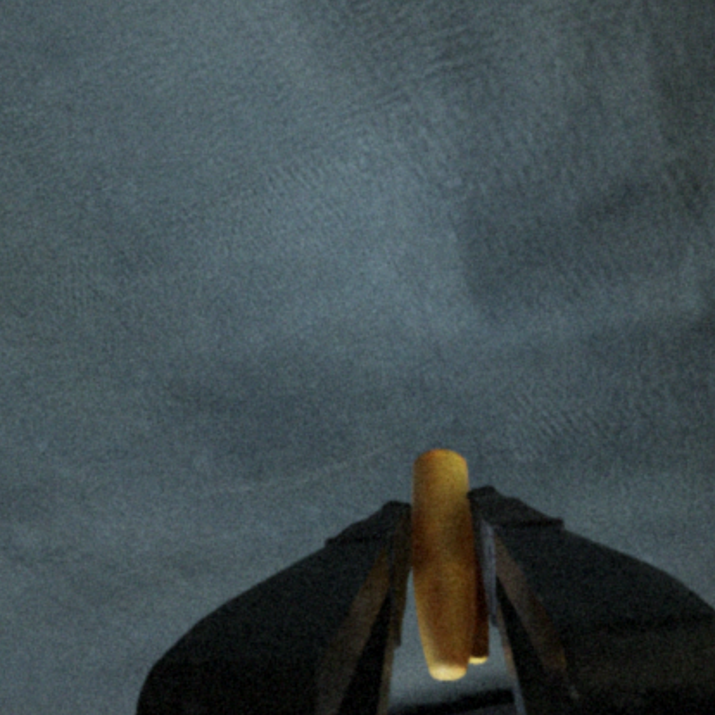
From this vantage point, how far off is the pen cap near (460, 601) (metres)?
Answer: approximately 0.123 m
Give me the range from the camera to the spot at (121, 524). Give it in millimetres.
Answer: approximately 259 mm
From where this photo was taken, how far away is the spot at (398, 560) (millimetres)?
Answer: approximately 127 mm
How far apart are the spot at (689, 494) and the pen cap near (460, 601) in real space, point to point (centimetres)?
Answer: approximately 14.5 cm
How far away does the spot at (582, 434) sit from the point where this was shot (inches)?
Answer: approximately 8.2 in
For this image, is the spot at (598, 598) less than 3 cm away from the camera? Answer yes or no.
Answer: no
